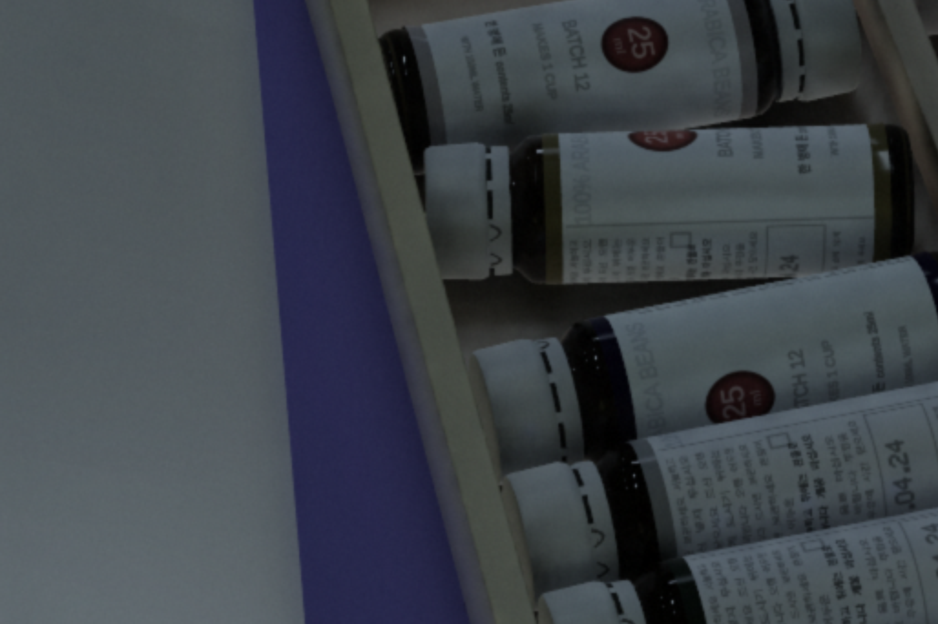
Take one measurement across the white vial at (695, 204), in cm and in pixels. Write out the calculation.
True size ≈ 6.4 cm
Edges: (511, 210), (913, 197)
Apparent size = √((913 - 511)² + (210 - 197)²) = 402 px
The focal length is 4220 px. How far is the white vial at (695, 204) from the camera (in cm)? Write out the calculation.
Distance from the camera = focal length × true size / apparent size = 4220 × 6.4 / 402 = 67.2 cm
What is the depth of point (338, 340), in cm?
68.1
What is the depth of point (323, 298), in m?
0.69
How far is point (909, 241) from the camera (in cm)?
67.4
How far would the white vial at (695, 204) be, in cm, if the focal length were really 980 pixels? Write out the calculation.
Distance from the camera = focal length × true size / apparent size = 980 × 6.4 / 402 = 15.6 cm
